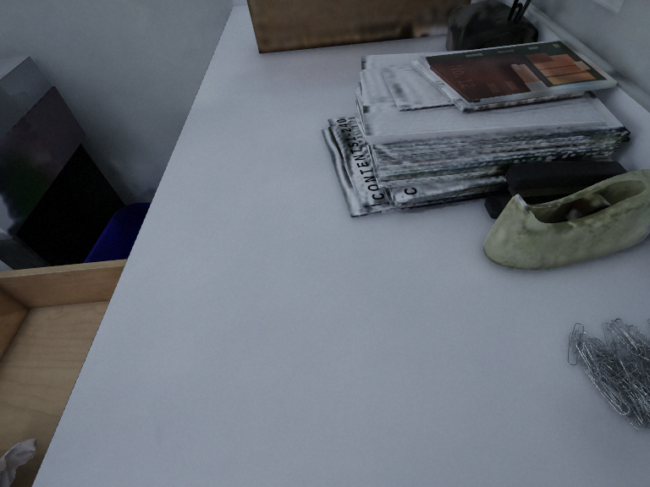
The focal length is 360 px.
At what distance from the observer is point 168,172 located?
1.782ft

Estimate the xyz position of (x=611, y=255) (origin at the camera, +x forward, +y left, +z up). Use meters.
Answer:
(0.362, -0.310, -0.013)

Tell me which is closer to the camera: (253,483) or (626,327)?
(253,483)

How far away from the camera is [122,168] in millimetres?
1480

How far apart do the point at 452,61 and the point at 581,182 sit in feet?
0.732

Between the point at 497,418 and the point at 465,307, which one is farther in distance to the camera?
the point at 465,307

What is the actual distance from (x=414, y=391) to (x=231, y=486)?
0.520ft

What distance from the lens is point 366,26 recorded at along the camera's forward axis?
762 millimetres

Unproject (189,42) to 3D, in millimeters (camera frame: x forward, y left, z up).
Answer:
(1129, 410, 614)

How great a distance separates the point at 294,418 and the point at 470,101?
0.370m

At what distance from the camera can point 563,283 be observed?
0.348 metres

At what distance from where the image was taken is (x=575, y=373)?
291 mm

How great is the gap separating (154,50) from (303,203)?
39.29 inches

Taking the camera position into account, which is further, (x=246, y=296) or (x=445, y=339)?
(x=246, y=296)

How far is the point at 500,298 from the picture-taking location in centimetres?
34.6

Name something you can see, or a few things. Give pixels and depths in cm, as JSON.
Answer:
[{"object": "white paper", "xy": [19, 451], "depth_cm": 42.7}, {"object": "booklet", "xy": [552, 72], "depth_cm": 42.3}, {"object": "tape dispenser", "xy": [531, 239], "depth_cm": 33.6}]

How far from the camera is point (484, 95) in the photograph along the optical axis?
0.395 metres

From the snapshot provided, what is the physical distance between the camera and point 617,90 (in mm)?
404
